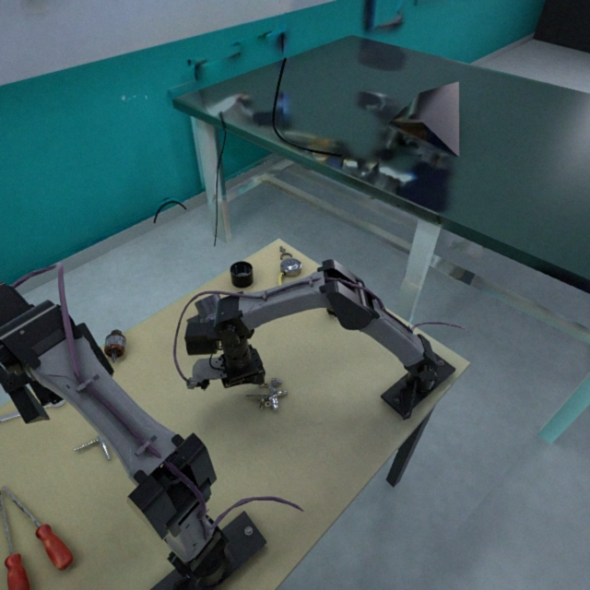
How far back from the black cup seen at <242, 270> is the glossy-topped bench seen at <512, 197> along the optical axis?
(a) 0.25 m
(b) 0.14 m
a

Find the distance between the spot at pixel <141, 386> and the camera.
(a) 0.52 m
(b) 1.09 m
b

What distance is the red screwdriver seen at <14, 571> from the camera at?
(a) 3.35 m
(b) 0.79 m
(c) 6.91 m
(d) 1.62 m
b

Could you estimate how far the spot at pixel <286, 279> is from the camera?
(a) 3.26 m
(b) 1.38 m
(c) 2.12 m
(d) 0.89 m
b

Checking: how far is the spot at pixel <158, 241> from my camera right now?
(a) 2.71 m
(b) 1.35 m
a

